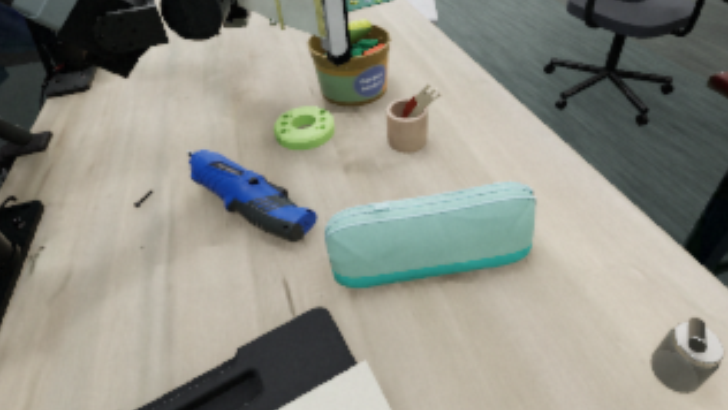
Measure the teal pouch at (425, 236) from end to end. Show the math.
True size: about 20.9 cm
Endpoints: (327, 253), (534, 218)
Size in pixels = sqrt((534 - 327)^2 + (253 - 218)^2) = 210 px
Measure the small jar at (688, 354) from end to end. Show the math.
True size: about 6.0 cm
Endpoints: (661, 382), (711, 331)
Size in pixels = sqrt((711 - 661)^2 + (382 - 331)^2) = 71 px
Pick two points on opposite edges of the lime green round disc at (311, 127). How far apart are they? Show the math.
True size: about 8.9 cm
Endpoints: (274, 127), (334, 127)
Size in pixels = 334 - 274 = 60 px
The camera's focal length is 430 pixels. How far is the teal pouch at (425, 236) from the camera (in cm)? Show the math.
Distance from the camera = focal length * true size / size in pixels = 430 * 20.9 / 210 = 42.8 cm
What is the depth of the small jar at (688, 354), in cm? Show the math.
Distance from the camera = focal length * true size / size in pixels = 430 * 6.0 / 71 = 36.3 cm
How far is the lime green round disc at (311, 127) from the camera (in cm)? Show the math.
Distance from the camera = focal length * true size / size in pixels = 430 * 8.9 / 60 = 63.8 cm
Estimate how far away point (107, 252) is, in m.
0.49
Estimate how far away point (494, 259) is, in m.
0.44
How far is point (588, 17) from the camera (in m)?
1.86
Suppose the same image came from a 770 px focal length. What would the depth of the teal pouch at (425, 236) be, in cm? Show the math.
Distance from the camera = focal length * true size / size in pixels = 770 * 20.9 / 210 = 76.6 cm
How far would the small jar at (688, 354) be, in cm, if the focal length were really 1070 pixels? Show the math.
Distance from the camera = focal length * true size / size in pixels = 1070 * 6.0 / 71 = 90.4 cm
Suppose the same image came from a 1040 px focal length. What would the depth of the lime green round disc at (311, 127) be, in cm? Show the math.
Distance from the camera = focal length * true size / size in pixels = 1040 * 8.9 / 60 = 154.3 cm
